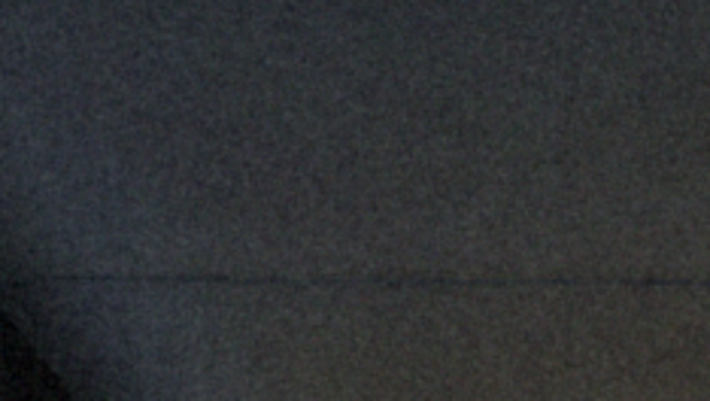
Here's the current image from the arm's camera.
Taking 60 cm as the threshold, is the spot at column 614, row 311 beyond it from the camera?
no
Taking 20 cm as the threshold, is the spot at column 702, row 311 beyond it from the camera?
yes
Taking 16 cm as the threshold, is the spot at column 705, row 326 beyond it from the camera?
yes
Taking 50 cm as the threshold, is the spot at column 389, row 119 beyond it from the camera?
no
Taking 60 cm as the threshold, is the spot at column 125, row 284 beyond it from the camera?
no
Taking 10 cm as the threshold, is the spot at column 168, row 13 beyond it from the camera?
yes
